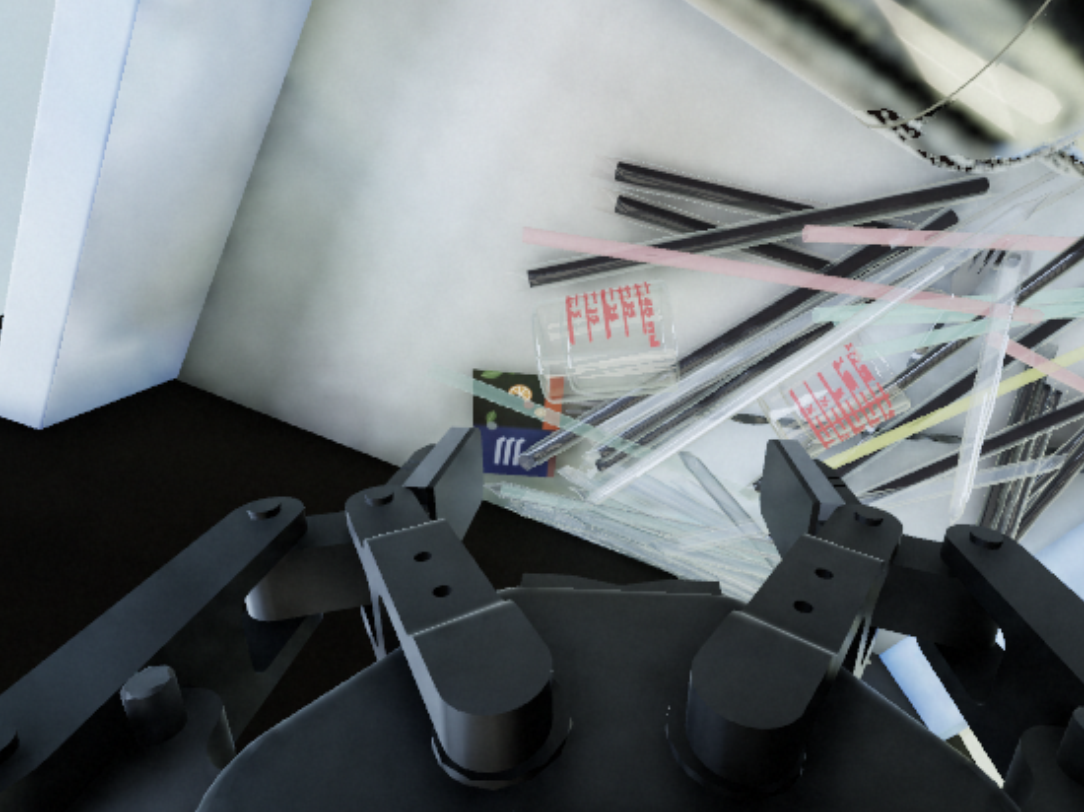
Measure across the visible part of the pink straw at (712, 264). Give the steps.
Physical size ≈ 14.0 cm
Edges: (522, 234), (886, 293)
Apparent size = sqrt((886 - 522)^2 + (293 - 234)^2) = 369 px
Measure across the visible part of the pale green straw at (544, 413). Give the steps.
Physical size ≈ 10.8 cm
Edges: (427, 368), (648, 454)
Apparent size = sqrt((648 - 427)^2 + (454 - 368)^2) = 237 px
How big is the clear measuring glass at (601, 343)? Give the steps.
Physical size ≈ 5.2 cm
Edges: (534, 352), (675, 334)
Apparent size = sqrt((675 - 534)^2 + (352 - 334)^2) = 142 px
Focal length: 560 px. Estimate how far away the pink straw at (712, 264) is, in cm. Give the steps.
Distance = focal length * physical size / apparent size = 560 * 14.0 / 369 = 21.2 cm
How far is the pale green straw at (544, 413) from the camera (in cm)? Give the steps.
Distance = focal length * physical size / apparent size = 560 * 10.8 / 237 = 25.5 cm
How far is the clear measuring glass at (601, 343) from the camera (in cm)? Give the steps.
Distance = focal length * physical size / apparent size = 560 * 5.2 / 142 = 20.5 cm
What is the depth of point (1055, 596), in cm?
8.4
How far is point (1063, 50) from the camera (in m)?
0.13
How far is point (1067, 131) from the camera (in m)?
0.15
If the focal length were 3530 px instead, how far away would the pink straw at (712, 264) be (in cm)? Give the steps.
Distance = focal length * physical size / apparent size = 3530 * 14.0 / 369 = 133.9 cm
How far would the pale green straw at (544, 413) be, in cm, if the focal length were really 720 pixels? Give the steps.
Distance = focal length * physical size / apparent size = 720 * 10.8 / 237 = 32.8 cm
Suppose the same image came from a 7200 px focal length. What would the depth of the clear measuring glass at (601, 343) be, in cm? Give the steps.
Distance = focal length * physical size / apparent size = 7200 * 5.2 / 142 = 263.7 cm
